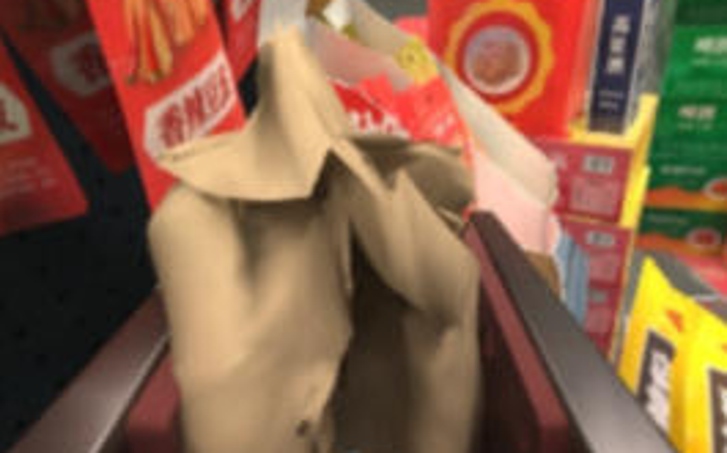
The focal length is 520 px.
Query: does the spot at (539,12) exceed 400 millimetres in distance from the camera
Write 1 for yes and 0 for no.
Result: 1
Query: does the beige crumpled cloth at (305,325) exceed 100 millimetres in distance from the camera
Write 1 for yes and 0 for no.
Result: 0
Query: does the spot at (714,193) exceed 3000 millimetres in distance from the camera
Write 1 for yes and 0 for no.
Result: 0
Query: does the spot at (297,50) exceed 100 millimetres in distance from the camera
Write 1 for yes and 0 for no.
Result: 0
